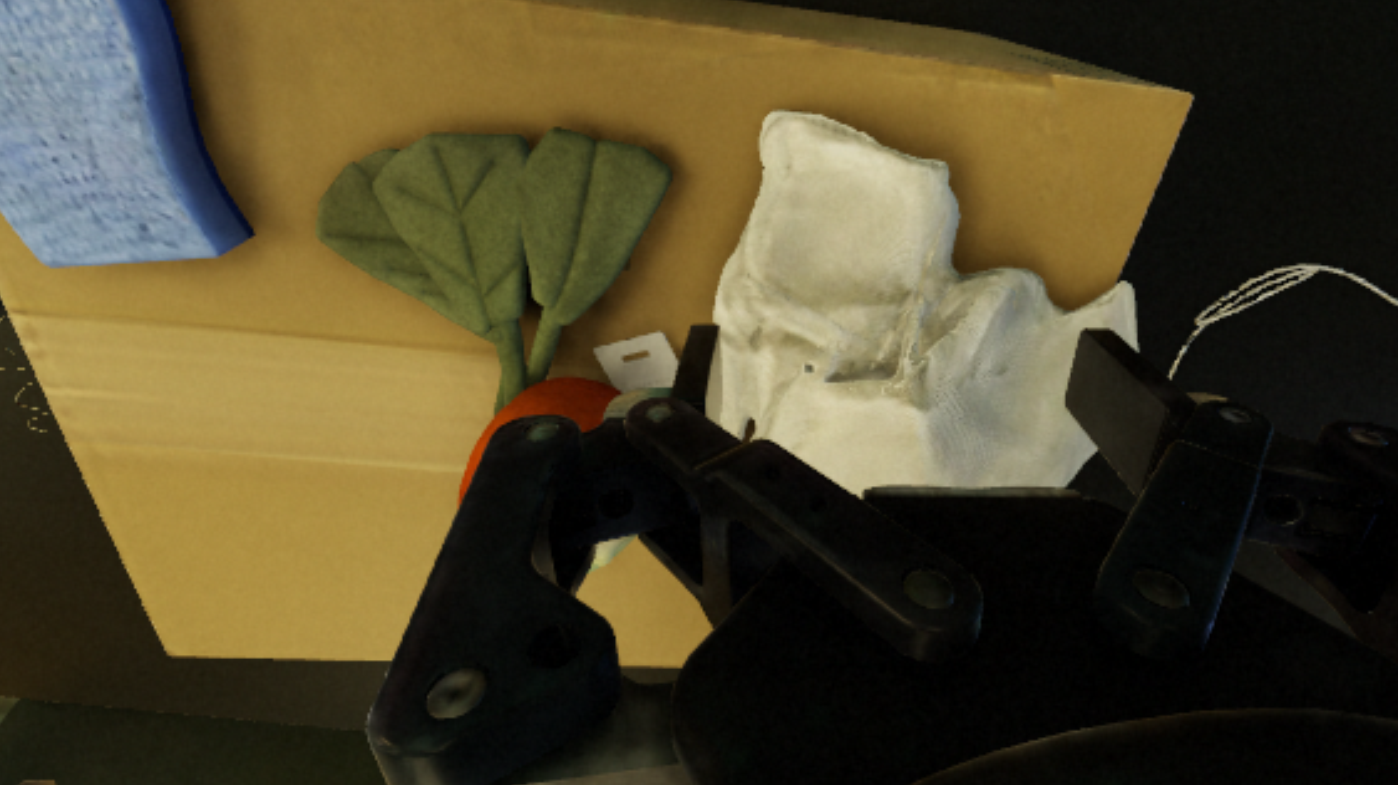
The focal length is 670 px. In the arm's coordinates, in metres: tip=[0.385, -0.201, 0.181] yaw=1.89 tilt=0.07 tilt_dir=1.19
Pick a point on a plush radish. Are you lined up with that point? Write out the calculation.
Plush radish: at (423, 219)
Going straight down, the gripper lands at: (837, 219)
Offset right in the image: about -0.156 m
Offset up in the image: about -0.004 m
Image right, in the arm's axes = (cos(yaw), sin(yaw)) = (cos(1.89), sin(1.89)) = (-0.314, 0.949)
Image up, in the arm's axes = (-sin(yaw), cos(yaw)) = (-0.949, -0.314)
Move = offset right * image right + offset up * image up = -0.156 * (-0.314, 0.949) + (-0.004) * (-0.949, -0.314) = (0.053, -0.147) m
Target = tip + move = (0.385, -0.201) + (0.053, -0.147) = (0.438, -0.348) m
Distance to move = sqrt(0.053^2 + (-0.147)^2) = 0.156 m
Lined up (within 0.02 m)? 0.156 >= 0.02, so no
